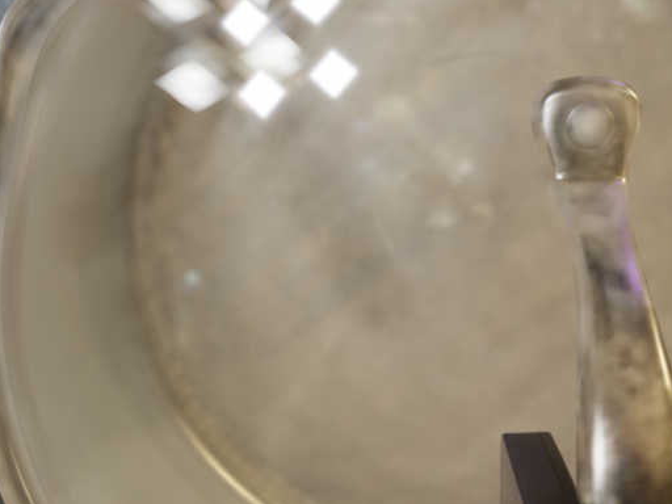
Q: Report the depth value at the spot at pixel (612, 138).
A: 16.1 centimeters
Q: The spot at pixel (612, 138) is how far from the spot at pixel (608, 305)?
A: 2.9 centimeters
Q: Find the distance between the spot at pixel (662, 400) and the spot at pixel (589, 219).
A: 2.9 centimeters
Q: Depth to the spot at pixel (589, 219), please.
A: 15.5 centimeters
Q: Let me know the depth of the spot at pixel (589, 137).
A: 16.0 centimeters
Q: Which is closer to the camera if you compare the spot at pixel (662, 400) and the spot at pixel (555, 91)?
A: the spot at pixel (662, 400)
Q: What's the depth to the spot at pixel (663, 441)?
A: 13.7 centimeters
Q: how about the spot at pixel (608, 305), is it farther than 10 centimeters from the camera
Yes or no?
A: yes
